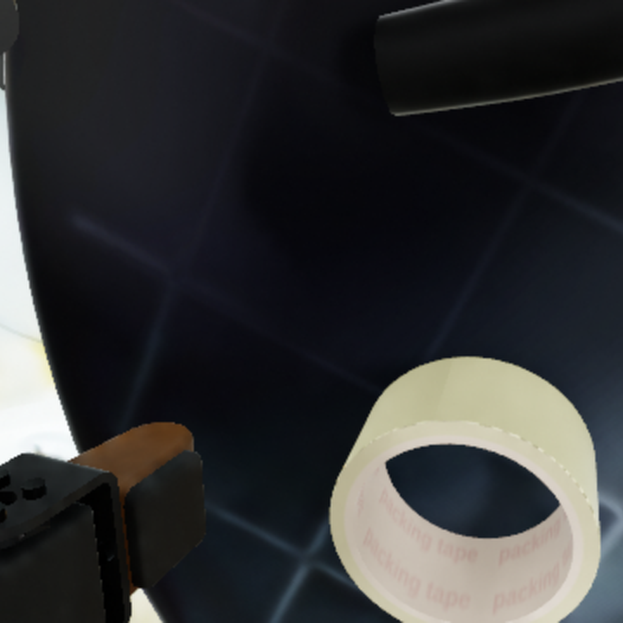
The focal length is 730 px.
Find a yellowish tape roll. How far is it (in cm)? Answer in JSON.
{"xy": [409, 571], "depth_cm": 28.3}
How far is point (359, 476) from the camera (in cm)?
25.1
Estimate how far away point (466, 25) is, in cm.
20.5
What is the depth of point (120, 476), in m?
0.142
